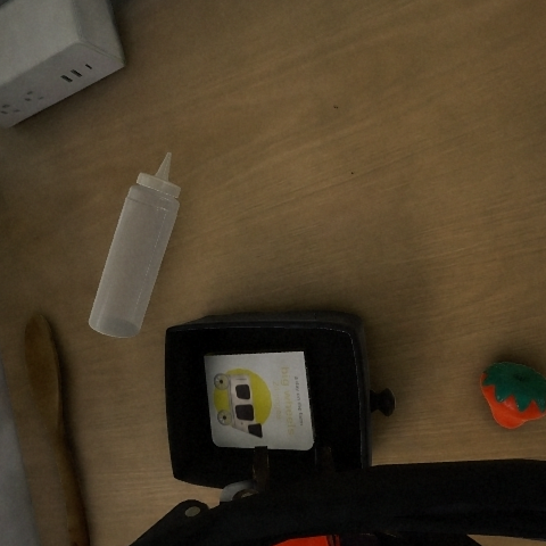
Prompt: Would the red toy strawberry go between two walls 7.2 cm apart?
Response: Yes

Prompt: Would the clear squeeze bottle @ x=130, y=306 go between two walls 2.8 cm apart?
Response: No

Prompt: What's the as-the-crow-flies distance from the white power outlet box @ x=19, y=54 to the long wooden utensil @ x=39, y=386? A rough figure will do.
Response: Estimated: 37 cm.

